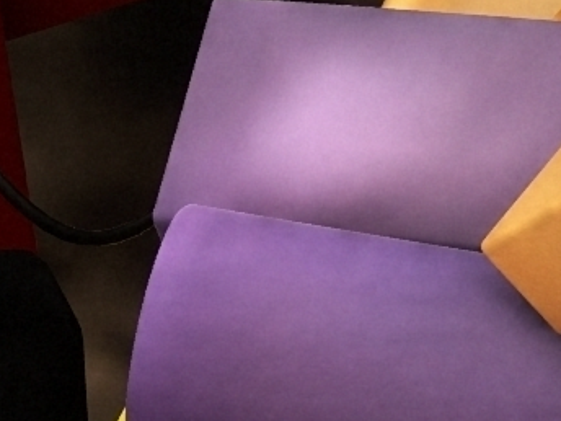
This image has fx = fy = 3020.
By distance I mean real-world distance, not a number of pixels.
Operator: How far off is the point at x=41, y=398 from the point at x=10, y=150?
Robot: about 0.831 m
Operator: How far off is the point at x=209, y=38 from the point at x=279, y=134?
Robot: about 0.020 m
Operator: How far off is the point at x=25, y=336 from the point at x=361, y=51?
Robot: about 0.332 m
Operator: Along the viewing direction, how far away is the point at x=437, y=227?
Robot: about 0.391 m
